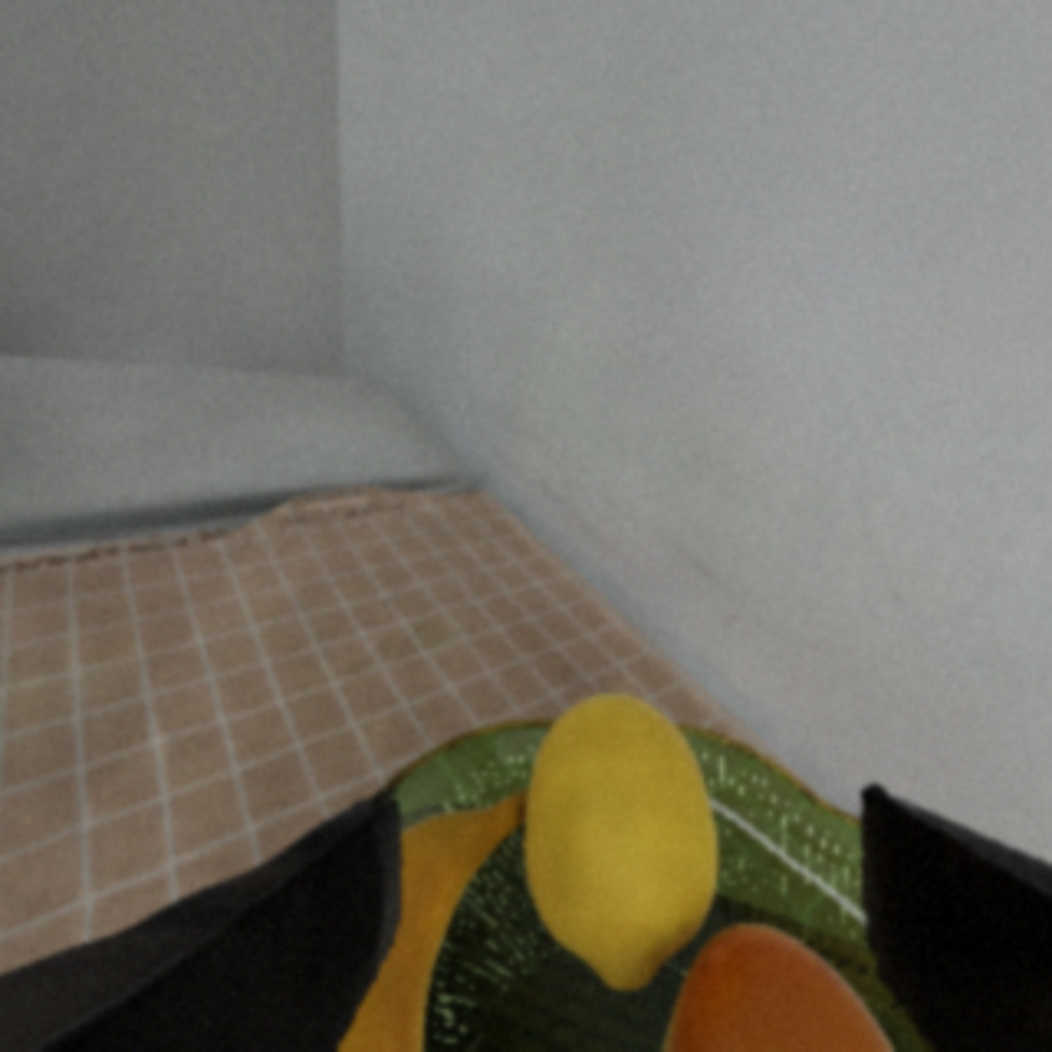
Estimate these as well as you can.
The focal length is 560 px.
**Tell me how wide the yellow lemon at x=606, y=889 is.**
Approx. 6.0 cm

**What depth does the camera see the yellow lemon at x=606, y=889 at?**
Approx. 15.7 cm

